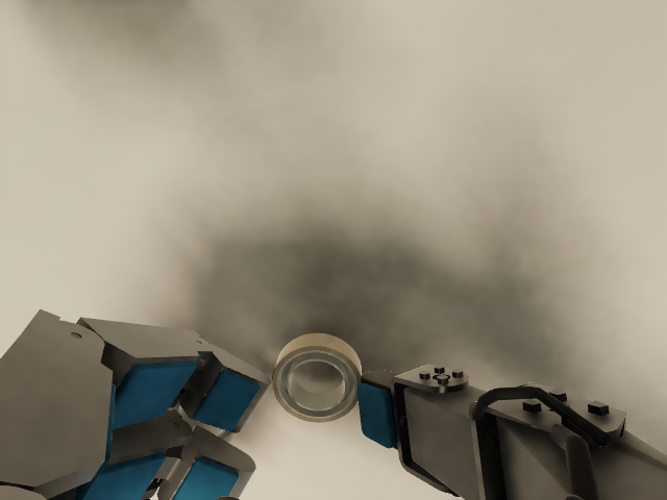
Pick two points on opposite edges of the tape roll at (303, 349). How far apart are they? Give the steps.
Real span ≈ 4.2 cm
Edges: (311, 421), (321, 333)
Span in pixels = sqrt((321 - 311)^2 + (421 - 333)^2) = 89 px
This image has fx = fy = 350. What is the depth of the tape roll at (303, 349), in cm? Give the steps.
Depth = focal length * real span / span in pixels = 350 * 4.2 / 89 = 16.5 cm
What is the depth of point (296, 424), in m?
0.20
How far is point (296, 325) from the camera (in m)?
0.18
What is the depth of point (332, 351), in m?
0.15
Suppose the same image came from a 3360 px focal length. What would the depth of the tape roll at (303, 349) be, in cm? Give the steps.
Depth = focal length * real span / span in pixels = 3360 * 4.2 / 89 = 158.6 cm
